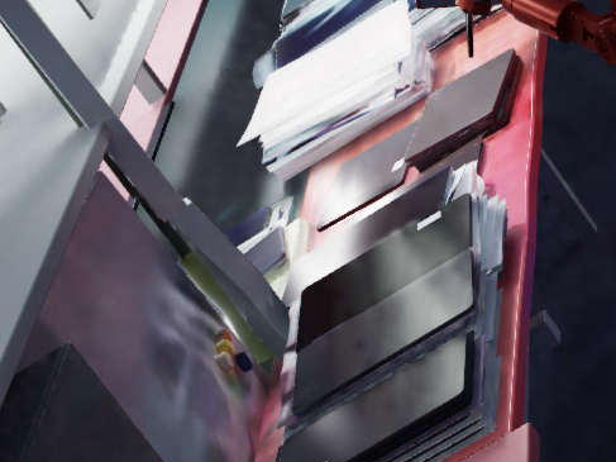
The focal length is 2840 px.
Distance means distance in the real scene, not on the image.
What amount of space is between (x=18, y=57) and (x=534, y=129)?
0.953m

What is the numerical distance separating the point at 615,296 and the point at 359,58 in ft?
3.690

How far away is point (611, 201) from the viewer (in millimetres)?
5999

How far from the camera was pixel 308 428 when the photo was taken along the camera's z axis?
11.429 feet

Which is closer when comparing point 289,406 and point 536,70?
point 289,406

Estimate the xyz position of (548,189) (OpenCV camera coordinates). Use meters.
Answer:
(0.496, -0.086, 5.862)

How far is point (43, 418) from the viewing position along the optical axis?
320.1cm

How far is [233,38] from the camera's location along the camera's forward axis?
6018 mm

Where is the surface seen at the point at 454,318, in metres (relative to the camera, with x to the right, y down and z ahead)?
(0.180, 0.107, 3.481)

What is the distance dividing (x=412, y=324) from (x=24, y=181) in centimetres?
60.3

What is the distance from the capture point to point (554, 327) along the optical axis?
381.5 cm

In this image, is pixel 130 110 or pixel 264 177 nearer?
pixel 264 177

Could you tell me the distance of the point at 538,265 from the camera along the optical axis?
5.953 metres

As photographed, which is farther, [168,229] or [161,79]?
[161,79]

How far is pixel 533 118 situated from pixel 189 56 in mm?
2070

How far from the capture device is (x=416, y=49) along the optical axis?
4.707 metres

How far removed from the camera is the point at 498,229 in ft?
12.277
